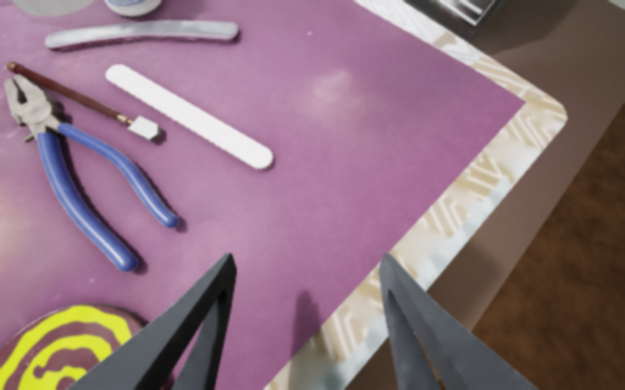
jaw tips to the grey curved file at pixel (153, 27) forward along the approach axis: 218 millimeters
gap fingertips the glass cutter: 177 millimeters
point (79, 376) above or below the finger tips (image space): below
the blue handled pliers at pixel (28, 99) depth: 200 millimeters
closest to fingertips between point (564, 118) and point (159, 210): point (159, 210)
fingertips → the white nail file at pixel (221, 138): 138 millimeters
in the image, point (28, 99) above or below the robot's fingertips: above
